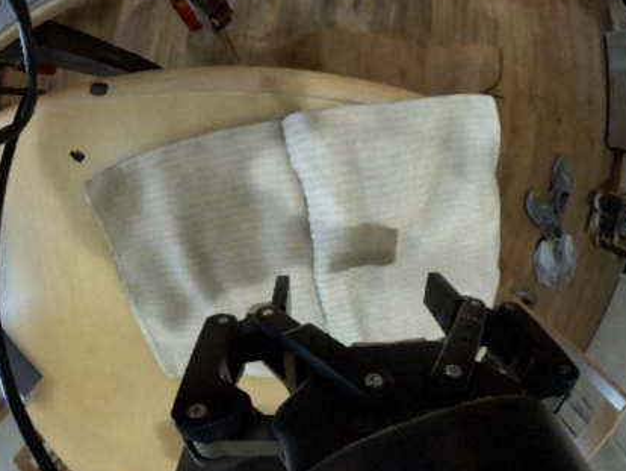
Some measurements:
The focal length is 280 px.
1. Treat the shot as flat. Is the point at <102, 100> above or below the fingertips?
above
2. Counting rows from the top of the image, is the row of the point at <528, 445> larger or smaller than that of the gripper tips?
larger
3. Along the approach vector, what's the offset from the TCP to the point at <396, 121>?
33 mm
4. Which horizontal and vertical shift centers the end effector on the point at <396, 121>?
right by 29 mm; up by 101 mm
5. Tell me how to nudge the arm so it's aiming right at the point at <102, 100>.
left by 202 mm; up by 141 mm
